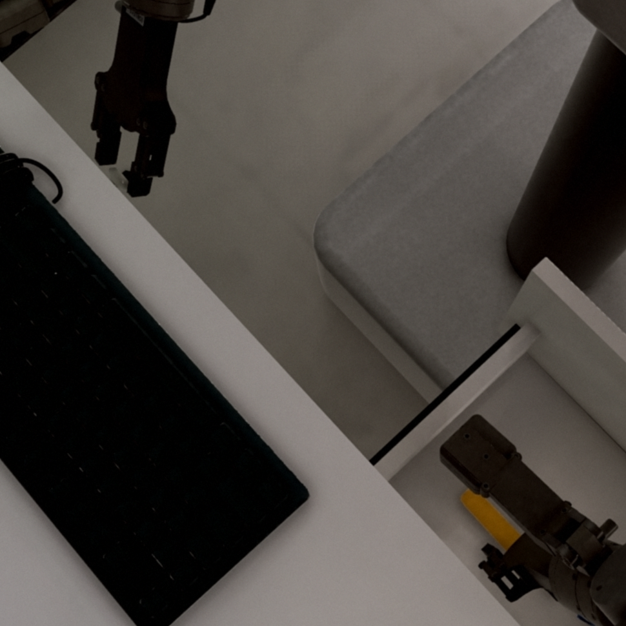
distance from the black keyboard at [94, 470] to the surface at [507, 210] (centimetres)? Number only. 72.7
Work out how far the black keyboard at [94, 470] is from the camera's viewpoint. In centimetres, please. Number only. 65.4
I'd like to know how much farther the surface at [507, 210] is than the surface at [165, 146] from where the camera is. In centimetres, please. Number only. 43.9
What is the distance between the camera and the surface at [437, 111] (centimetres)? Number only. 126.0
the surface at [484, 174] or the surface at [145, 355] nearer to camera surface at [145, 355]
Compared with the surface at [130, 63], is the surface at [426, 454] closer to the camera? No.
